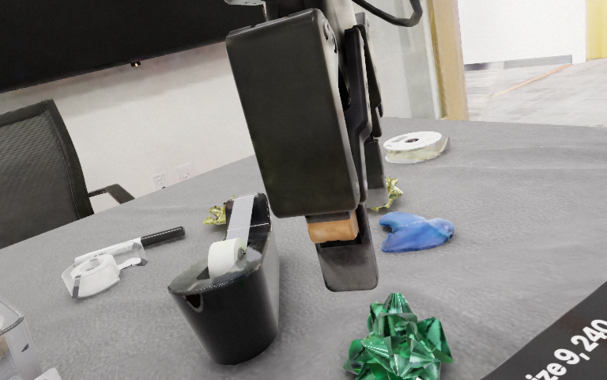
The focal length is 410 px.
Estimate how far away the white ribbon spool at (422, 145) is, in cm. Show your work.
Physical size ≈ 9.0 cm
Edges: (385, 151), (450, 142)
Apparent size = √((450 − 385)² + (151 − 142)²) = 66 px
Depth = focal length × physical size ÷ apparent size = 410 × 9.0 ÷ 66 = 55.9 cm
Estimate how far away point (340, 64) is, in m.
0.150
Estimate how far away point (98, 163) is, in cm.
176.8
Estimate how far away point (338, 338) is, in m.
0.276
